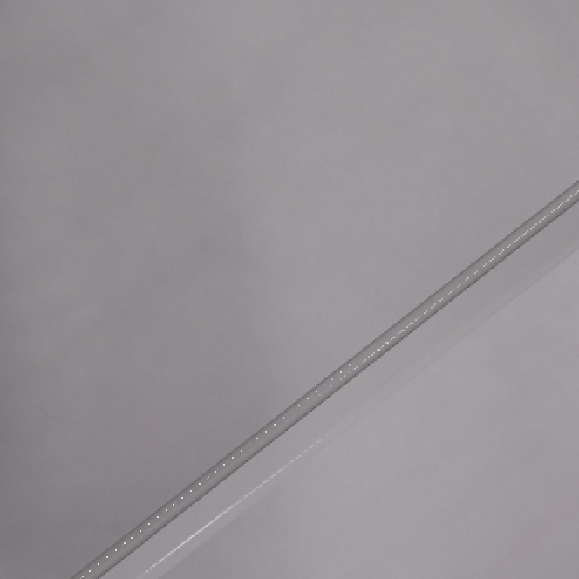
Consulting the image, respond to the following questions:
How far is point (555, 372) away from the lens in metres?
0.27

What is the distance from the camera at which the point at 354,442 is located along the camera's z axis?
10.51 inches

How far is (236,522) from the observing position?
264 mm

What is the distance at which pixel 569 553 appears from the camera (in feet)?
0.85

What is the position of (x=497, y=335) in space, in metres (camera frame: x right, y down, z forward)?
(0.047, 0.011, 0.271)

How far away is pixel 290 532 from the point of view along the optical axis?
26.3cm

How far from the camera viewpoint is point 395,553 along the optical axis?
10.25 inches

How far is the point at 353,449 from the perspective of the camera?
267 mm

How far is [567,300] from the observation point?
0.27 metres

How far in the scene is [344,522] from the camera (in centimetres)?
26.3
